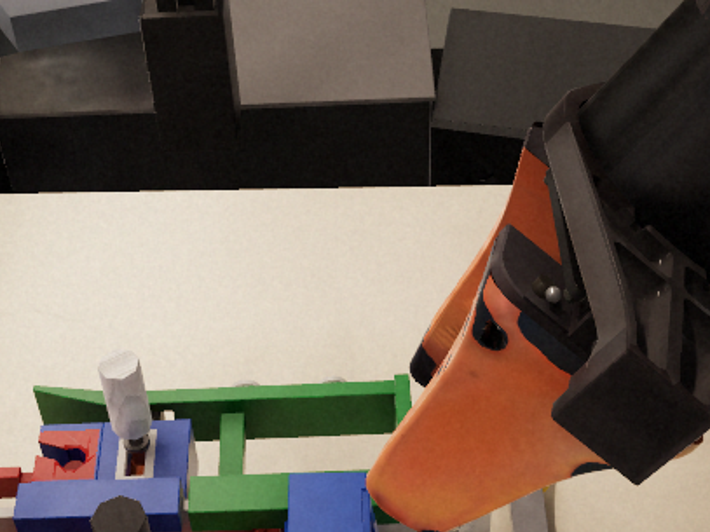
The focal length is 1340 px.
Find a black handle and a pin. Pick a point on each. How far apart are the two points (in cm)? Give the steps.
Black handle: pixel (122, 531), depth ≈ 34.7 cm
Pin: pixel (133, 393), depth ≈ 40.9 cm
Gap across the image ≈ 3.1 cm
Depth gap = 40.9 - 34.7 = 6.2 cm
Straight-line distance = √(gap across the image² + depth gap²) = √(3.1² + 6.2²) = 6.9 cm
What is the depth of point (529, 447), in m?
0.284
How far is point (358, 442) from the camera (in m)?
0.509
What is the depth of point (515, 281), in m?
0.261
